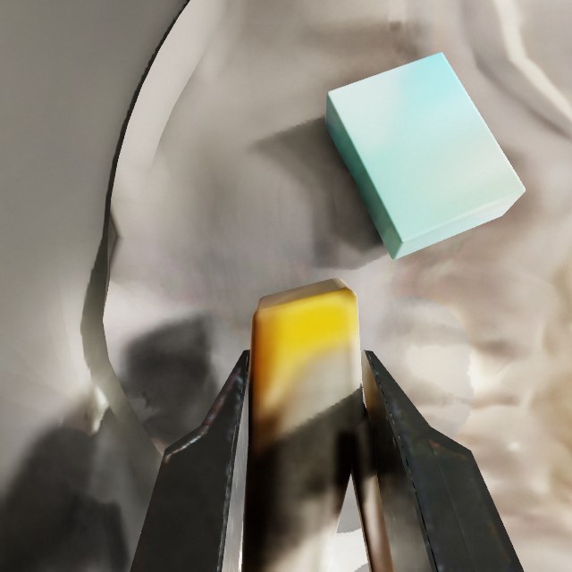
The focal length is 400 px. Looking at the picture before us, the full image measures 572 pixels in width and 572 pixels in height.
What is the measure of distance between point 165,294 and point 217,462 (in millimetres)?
83

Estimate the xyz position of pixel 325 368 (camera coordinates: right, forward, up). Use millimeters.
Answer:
(8, 86, -18)

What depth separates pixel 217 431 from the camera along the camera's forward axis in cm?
7.2

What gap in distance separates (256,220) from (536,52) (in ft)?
0.349

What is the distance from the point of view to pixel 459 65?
126mm

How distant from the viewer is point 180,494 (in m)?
0.061

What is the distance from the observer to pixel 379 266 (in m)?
0.126

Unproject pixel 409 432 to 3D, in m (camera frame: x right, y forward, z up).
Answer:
(0.022, 0.071, -0.026)

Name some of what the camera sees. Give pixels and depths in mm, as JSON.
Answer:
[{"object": "pale turquoise box", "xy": [462, 172], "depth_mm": 101}]

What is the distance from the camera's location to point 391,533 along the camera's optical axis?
7.3cm

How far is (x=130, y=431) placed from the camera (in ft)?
0.523

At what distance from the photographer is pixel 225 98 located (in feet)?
0.480

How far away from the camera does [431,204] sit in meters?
0.102

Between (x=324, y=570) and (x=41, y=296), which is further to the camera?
(x=41, y=296)

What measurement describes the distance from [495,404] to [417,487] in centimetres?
9.0

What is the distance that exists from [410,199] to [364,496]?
2.81 inches

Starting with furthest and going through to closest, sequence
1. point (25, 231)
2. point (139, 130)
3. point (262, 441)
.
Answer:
point (139, 130) → point (25, 231) → point (262, 441)

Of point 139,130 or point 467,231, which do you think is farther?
point 139,130
